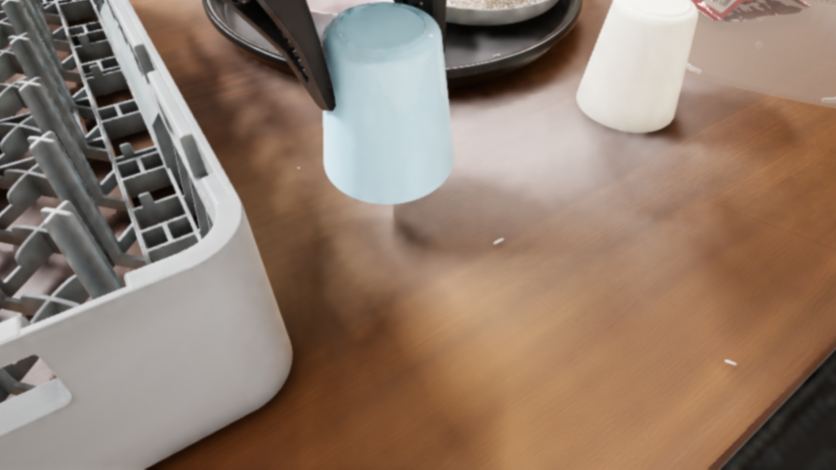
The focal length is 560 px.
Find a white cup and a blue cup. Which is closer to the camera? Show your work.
White cup: at (620, 76), depth: about 39.2 cm
Blue cup: at (406, 92), depth: about 25.8 cm
Compare the depths: 25.8 < 39.2
Closer to the camera: blue cup
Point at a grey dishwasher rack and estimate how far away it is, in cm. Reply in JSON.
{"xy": [199, 372], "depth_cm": 21.6}
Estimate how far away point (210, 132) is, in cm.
39.8
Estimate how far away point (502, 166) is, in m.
0.380
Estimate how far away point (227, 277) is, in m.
0.198
